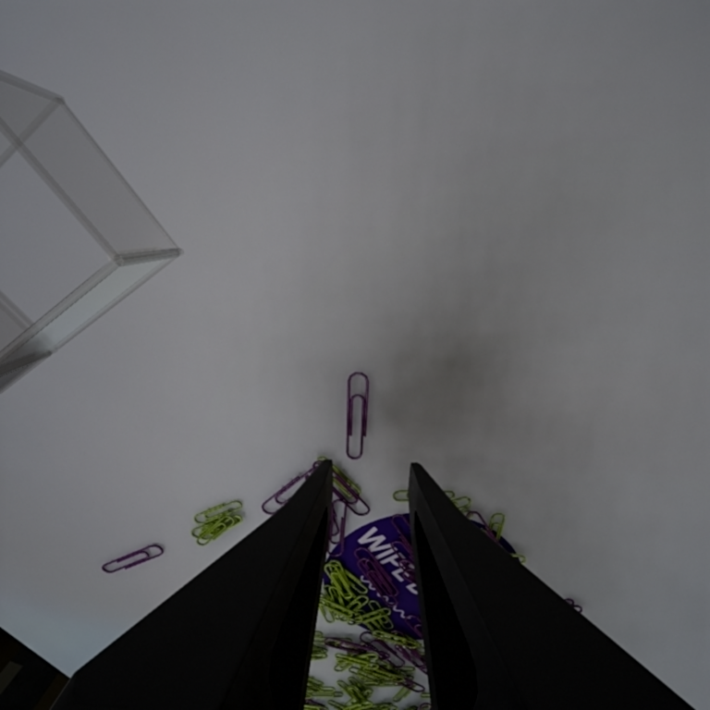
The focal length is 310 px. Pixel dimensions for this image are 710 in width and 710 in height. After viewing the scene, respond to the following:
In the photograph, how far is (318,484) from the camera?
0.280ft

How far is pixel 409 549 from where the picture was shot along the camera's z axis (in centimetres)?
18.0

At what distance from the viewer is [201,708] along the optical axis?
3.3 centimetres

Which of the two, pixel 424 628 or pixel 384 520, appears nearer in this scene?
pixel 424 628

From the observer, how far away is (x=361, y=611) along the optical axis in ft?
0.69

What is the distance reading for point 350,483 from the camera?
0.536 ft

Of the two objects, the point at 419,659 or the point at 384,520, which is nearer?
the point at 384,520

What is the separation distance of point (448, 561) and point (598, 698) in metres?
0.03

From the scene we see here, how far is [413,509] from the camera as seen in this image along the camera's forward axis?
0.10 meters

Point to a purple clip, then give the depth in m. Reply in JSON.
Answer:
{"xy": [363, 422], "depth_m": 0.149}

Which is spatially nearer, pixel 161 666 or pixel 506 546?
pixel 161 666

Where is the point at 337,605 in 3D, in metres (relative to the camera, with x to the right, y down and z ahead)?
(-0.011, 0.158, 0.196)

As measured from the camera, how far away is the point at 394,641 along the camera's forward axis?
0.692 feet

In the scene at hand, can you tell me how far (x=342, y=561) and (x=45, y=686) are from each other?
0.54 metres

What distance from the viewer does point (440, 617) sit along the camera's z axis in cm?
7.8

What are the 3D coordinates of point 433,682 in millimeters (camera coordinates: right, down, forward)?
(18, 76, 72)
